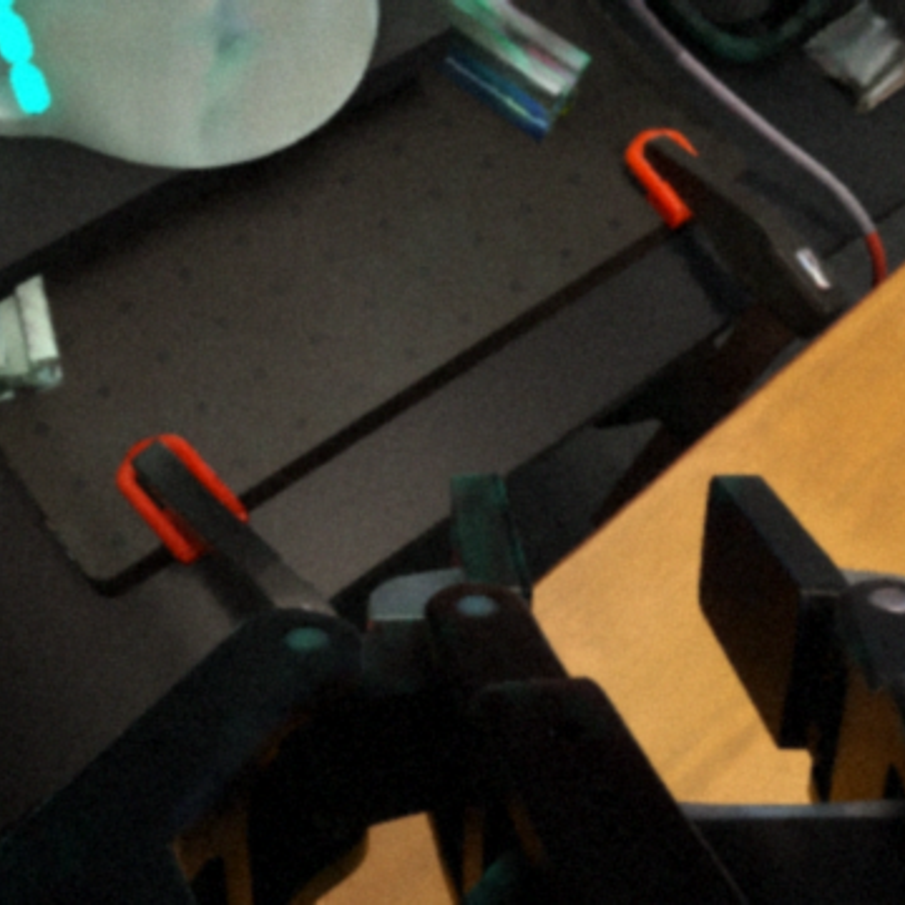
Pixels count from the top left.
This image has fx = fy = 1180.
Is the point at (x=830, y=300) sitting left or right of the fingertips?
(A) right (B) left
A

From the jaws, how far left or right is the point at (x=888, y=131)?
(A) right by 191 mm (B) left by 191 mm
A

Tool tip moves 400 mm along its heading. Still short of the point at (x=830, y=300) afterwards?
(A) No (B) Yes
A

by how far is the point at (x=888, y=131) above or below the gripper axis in the wrist cam image
up by 18 mm

Give the along-axis distance from the fingertip plane to the point at (x=888, y=131).
(A) 169 mm (B) 368 mm (C) 36 mm (D) 78 mm
B

